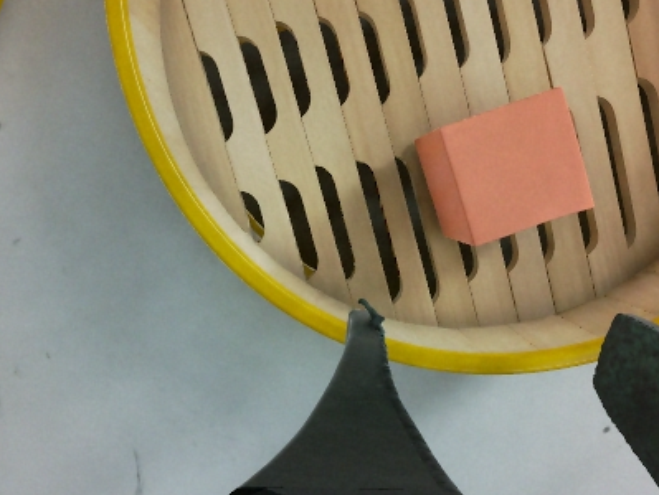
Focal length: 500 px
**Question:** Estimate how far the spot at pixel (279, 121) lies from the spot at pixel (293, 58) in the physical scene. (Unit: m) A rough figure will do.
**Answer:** 0.04 m

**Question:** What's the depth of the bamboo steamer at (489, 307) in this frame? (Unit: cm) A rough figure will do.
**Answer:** 18 cm

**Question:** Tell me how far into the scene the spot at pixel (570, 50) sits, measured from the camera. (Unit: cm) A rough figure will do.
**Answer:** 17 cm

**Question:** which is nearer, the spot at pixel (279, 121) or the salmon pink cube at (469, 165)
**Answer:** the salmon pink cube at (469, 165)

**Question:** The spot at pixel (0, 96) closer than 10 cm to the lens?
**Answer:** no

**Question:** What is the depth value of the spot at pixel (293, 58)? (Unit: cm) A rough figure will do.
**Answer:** 20 cm

